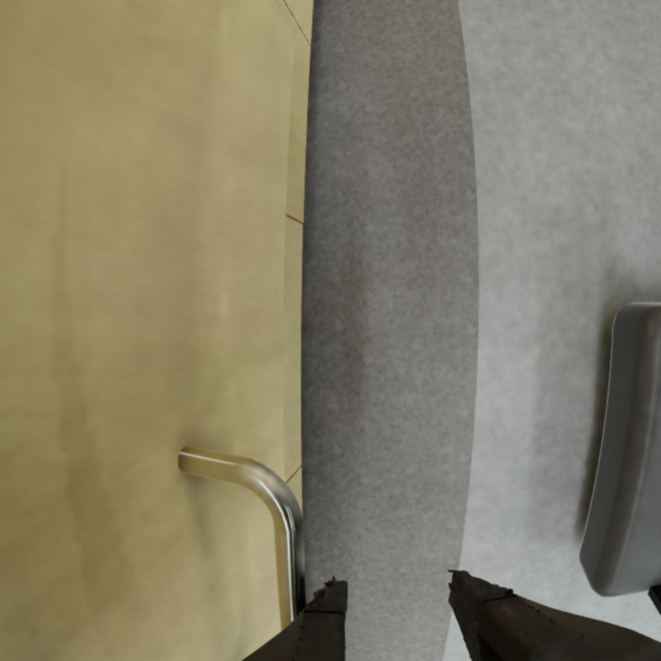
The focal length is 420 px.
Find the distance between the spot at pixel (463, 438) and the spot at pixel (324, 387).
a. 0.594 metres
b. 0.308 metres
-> b
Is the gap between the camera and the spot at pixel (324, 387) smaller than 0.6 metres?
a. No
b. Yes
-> a
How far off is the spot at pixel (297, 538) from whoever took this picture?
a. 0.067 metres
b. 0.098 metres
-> b
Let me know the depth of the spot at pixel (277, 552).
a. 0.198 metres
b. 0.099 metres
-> b
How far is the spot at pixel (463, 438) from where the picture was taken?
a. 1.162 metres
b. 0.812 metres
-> b
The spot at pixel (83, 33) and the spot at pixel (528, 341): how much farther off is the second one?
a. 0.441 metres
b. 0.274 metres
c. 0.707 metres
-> c
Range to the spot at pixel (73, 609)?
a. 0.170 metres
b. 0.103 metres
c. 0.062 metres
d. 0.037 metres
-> c
